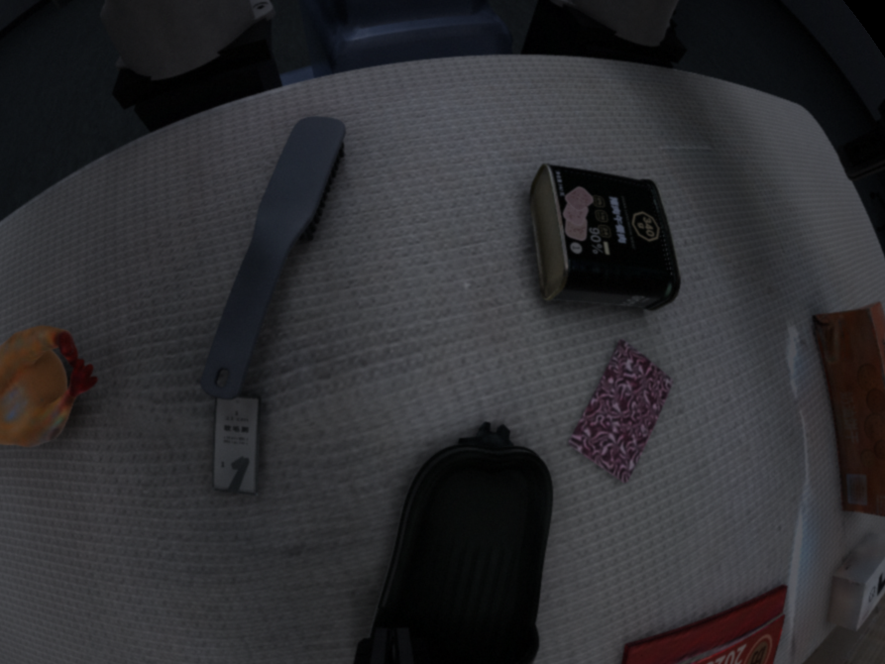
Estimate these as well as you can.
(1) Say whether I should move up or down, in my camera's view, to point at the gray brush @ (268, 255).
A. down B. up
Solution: B
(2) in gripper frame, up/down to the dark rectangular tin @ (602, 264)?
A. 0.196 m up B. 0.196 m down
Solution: A
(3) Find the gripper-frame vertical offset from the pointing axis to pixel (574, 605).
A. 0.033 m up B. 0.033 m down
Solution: B
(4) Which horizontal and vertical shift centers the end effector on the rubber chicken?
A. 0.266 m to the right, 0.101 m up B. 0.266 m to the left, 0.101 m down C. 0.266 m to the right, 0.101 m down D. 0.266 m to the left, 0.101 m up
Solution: D
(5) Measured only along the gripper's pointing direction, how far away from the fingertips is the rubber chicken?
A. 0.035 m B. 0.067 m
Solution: A
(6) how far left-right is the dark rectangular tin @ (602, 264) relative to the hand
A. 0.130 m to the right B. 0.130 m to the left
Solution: A
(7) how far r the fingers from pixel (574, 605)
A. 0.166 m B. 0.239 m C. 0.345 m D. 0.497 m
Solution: A
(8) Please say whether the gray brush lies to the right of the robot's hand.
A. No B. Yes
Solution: A
